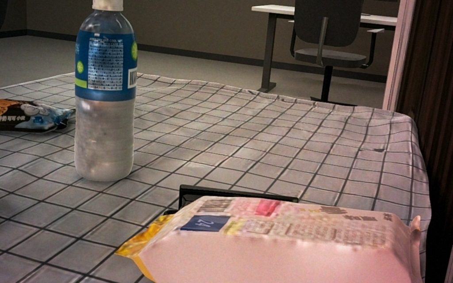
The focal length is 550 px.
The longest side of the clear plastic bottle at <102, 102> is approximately 179 millimeters.
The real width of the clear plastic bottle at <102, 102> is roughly 63 millimeters.
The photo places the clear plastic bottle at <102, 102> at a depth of 564 millimeters.
